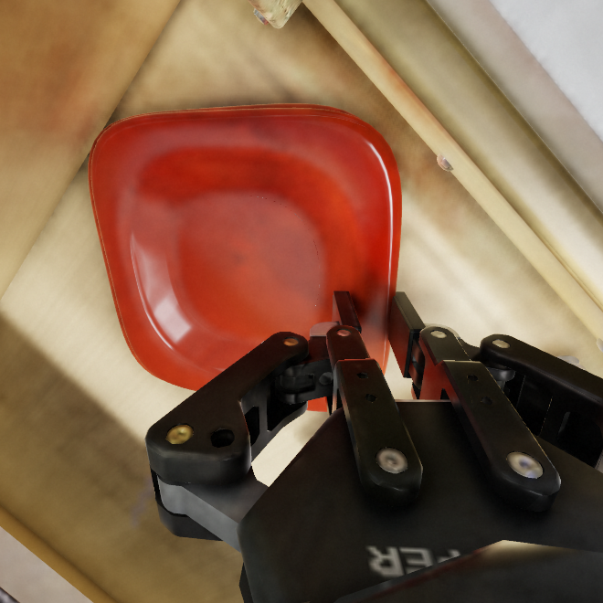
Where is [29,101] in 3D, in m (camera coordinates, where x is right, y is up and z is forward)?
(-0.104, 0.076, 0.132)

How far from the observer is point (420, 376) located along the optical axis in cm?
12.9

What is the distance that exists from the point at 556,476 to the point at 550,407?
4.5cm

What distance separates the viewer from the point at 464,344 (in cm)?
13.0

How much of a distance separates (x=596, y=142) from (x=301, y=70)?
0.13 m

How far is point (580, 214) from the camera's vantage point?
0.271 feet

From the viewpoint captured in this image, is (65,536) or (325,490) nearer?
(325,490)

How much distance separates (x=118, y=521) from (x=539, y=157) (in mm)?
387

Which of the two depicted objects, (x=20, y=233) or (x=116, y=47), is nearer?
(x=116, y=47)

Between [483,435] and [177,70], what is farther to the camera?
[177,70]

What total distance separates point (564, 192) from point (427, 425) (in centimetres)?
6.2

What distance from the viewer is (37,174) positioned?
169mm

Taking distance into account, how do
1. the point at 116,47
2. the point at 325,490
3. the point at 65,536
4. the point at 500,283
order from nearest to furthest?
the point at 325,490
the point at 116,47
the point at 500,283
the point at 65,536

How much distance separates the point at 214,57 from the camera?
0.15 m

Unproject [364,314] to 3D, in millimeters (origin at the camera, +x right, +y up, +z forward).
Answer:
(29, -6, 165)

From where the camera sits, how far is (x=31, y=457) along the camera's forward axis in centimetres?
31.0

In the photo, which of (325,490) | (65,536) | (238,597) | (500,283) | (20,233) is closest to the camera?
(325,490)

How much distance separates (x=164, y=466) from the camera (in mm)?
80

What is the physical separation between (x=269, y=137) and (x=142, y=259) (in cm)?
9.7

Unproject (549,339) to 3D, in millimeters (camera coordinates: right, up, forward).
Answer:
(118, -18, 176)

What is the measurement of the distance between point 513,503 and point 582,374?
0.185 ft

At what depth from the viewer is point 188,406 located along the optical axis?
0.09 metres

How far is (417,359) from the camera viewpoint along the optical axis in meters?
0.13
